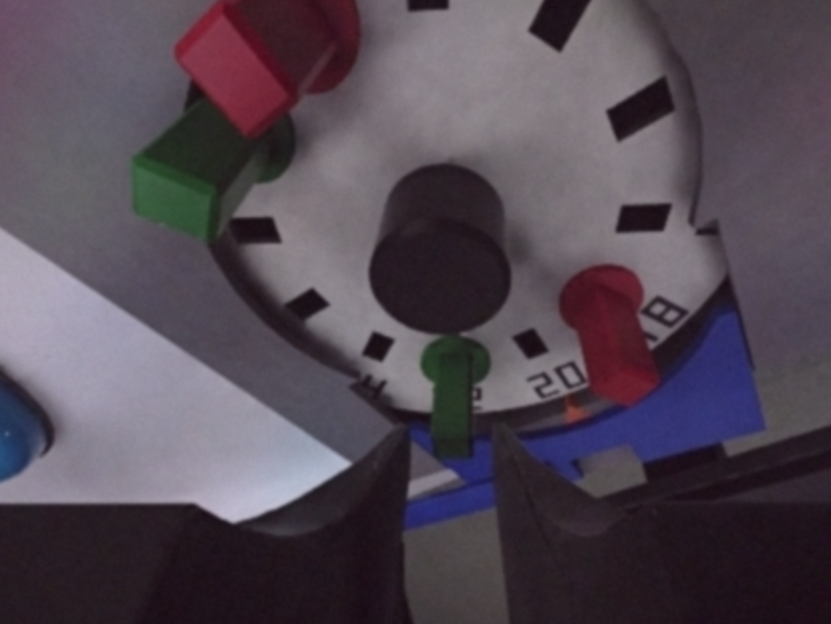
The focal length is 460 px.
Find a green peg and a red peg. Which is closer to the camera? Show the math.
Green peg: pixel (461, 355), depth ≈ 16.0 cm
Red peg: pixel (260, 25), depth ≈ 6.9 cm
Depths: 6.9 < 16.0
Closer: red peg
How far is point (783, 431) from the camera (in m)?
1.383
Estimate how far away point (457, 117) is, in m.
0.108
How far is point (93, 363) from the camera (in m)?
0.229
